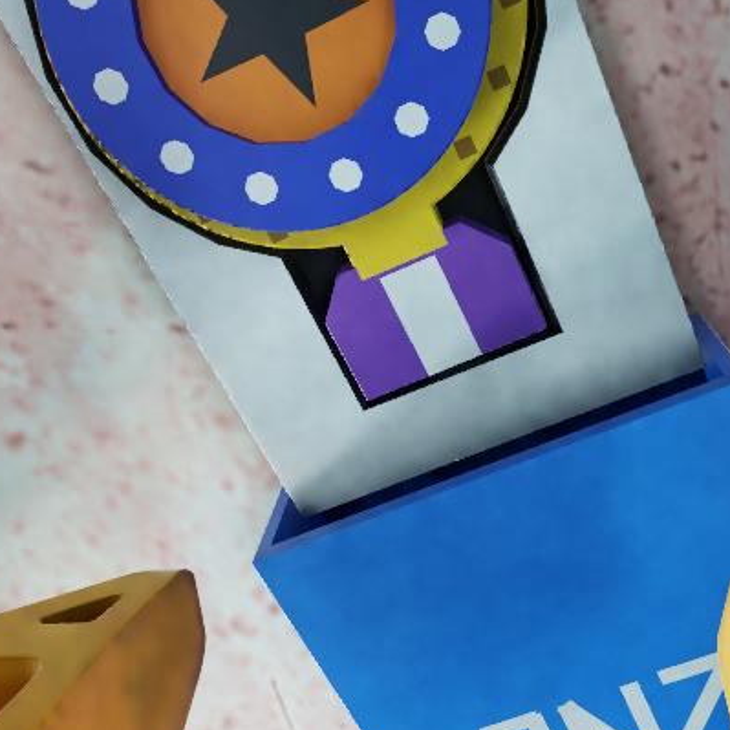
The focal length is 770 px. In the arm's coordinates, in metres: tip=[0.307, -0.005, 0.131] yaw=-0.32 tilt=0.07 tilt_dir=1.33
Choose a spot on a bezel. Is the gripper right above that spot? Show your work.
Bezel: pixel (346, 174)
Going straight down, the gripper lands at: (460, 421)
Offset right in the image ≈ -0.017 m
Offset up in the image ≈ 0.045 m
Image right, in the arm's axes = (cos(yaw), sin(yaw)) = (cos(-0.32), sin(-0.32)) = (0.949, -0.315)
Image up, in the arm's axes = (-sin(yaw), cos(yaw)) = (0.315, 0.949)
Move = offset right · image right + offset up · image up = -0.017 · (0.949, -0.315) + 0.045 · (0.315, 0.949) = (-0.002, 0.048) m
Target = tip + move = (0.307, -0.005) + (-0.002, 0.048) = (0.305, 0.043) m
Distance to move = √((-0.002)² + 0.048²) = 0.048 m
Lined up (within 0.02 m)? 0.048 ≥ 0.02, so no
